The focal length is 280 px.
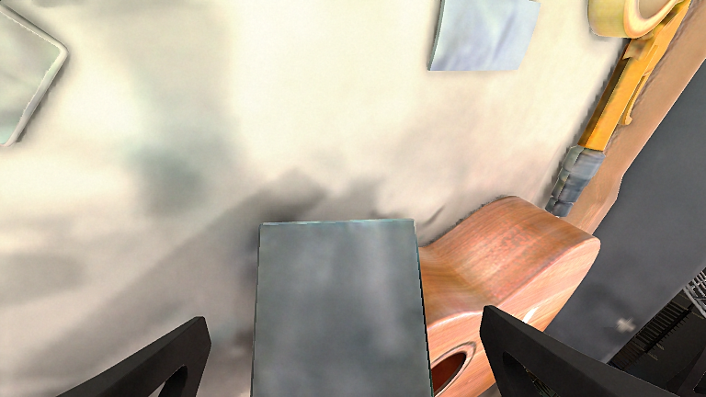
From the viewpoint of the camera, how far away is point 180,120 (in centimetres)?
9.8

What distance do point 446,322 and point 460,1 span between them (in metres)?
0.154

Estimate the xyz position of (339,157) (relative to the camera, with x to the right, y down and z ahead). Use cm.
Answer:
(-0.7, -2.0, 14.1)

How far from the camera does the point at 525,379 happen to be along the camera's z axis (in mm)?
86

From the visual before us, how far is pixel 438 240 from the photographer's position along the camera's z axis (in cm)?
22.5

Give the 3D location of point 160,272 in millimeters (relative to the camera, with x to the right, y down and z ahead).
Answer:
(-83, 32, 121)

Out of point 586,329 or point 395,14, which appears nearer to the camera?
point 395,14

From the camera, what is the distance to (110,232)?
4.07 inches

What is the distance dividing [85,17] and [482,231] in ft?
0.779

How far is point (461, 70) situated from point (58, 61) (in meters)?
0.159

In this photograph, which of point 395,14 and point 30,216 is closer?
point 30,216

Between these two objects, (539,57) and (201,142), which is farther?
(539,57)

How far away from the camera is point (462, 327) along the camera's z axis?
0.162 metres

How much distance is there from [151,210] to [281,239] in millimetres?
50

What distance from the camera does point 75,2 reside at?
73mm

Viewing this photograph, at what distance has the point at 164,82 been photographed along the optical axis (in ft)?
0.296

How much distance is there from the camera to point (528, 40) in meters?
0.165
